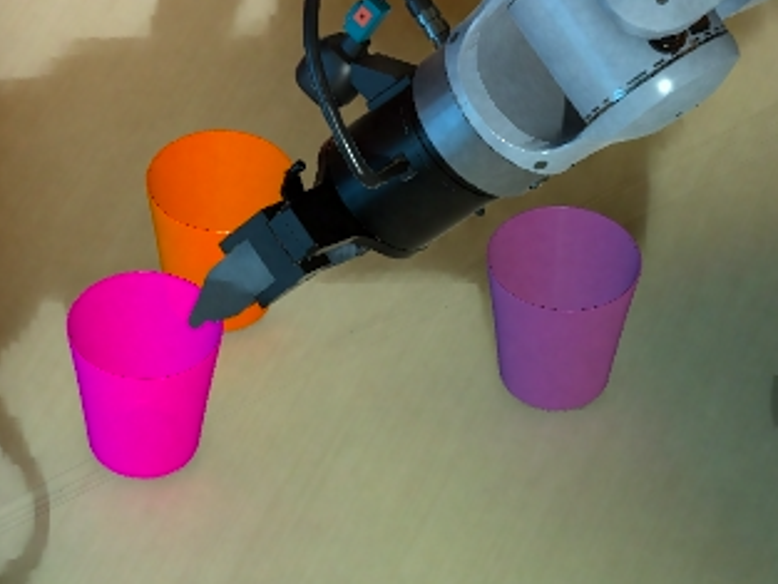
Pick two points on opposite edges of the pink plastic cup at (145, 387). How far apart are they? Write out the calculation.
True span: about 10.2 cm
Endpoints: (145, 270), (145, 479)
Span in pixels = 479 - 270 = 209 px
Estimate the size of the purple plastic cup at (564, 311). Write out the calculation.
True span: about 10.1 cm
Endpoints: (564, 206), (564, 409)
Span in pixels = 409 - 206 = 203 px
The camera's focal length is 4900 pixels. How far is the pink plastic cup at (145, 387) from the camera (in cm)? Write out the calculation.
Distance = focal length * true span / span in pixels = 4900 * 10.2 / 209 = 239.1 cm
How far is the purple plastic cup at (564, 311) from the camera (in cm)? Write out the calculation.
Distance = focal length * true span / span in pixels = 4900 * 10.1 / 203 = 243.8 cm
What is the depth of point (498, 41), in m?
2.21
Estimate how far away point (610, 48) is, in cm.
214.1
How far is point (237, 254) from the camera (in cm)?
224.7
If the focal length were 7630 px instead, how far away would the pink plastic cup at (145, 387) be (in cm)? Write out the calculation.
Distance = focal length * true span / span in pixels = 7630 * 10.2 / 209 = 372.4 cm
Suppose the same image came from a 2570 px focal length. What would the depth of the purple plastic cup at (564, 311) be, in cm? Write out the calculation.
Distance = focal length * true span / span in pixels = 2570 * 10.1 / 203 = 127.9 cm
